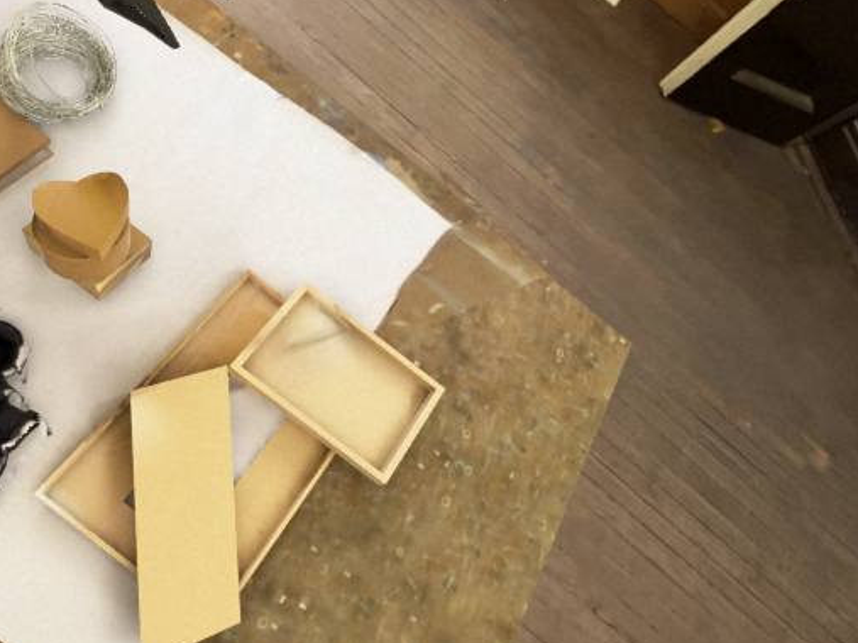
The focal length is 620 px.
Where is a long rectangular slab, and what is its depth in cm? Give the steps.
Pixel: (188, 481)
Edge pixels: (135, 518), (234, 514)
Apparent size = sqrt((234 - 135)^2 + (518 - 514)^2) = 99 px
Physical size ≈ 8.6 cm
Depth = focal length * physical size / apparent size = 620 * 8.6 / 99 = 53.9 cm
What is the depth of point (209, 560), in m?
0.559
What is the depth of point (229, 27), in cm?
83.5
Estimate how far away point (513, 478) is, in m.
0.739
